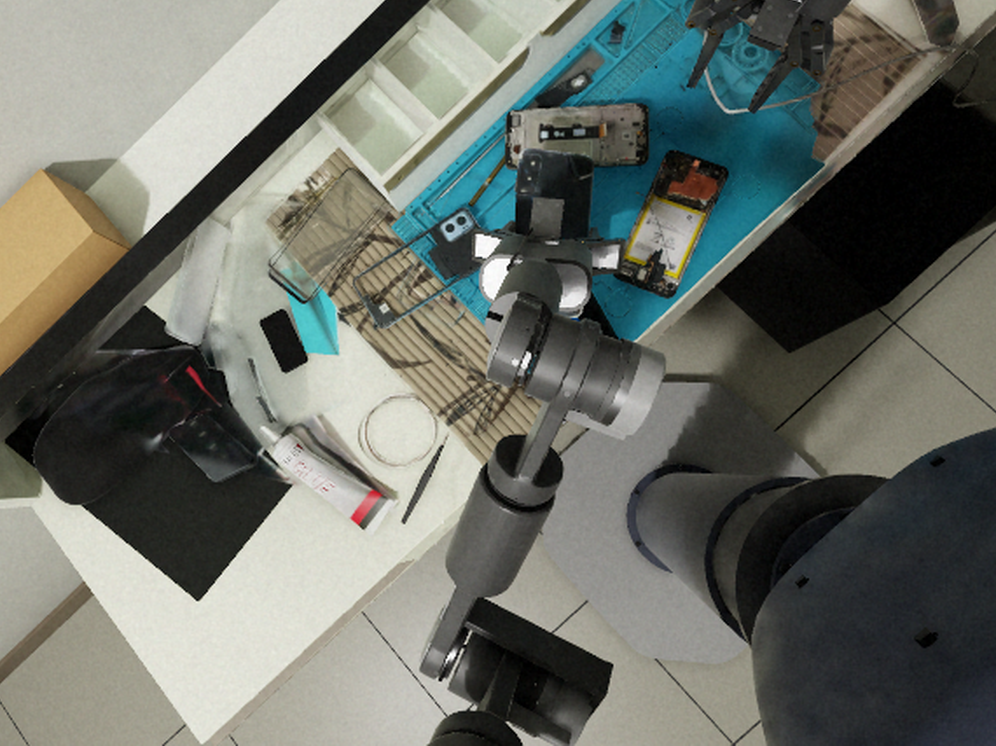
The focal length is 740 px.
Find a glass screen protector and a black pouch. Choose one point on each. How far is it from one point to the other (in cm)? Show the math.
Glass screen protector: at (313, 261), depth ≈ 90.4 cm
Black pouch: at (137, 402), depth ≈ 90.1 cm
Difference in the image plane ≈ 27.7 cm
Depth difference = 90.4 - 90.1 = 0.3 cm
Total distance = sqrt(difference in the image plane^2 + depth difference^2) = sqrt(27.7^2 + 0.3^2) = 27.7 cm
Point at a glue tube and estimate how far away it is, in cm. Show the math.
Location: (341, 497)
Edge pixels: (272, 446), (382, 518)
Size in the image = sqrt((382 - 272)^2 + (518 - 446)^2) = 131 px
True size ≈ 15.1 cm
Distance = focal length * true size / size in the image = 740 * 15.1 / 131 = 85.3 cm
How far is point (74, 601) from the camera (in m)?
1.646
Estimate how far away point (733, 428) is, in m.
1.451
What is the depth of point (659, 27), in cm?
86.2
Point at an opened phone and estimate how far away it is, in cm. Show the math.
Location: (677, 226)
Edge pixels: (641, 209), (700, 236)
Size in the image = sqrt((700 - 641)^2 + (236 - 209)^2) = 65 px
True size ≈ 7.1 cm
Distance = focal length * true size / size in the image = 740 * 7.1 / 65 = 80.8 cm
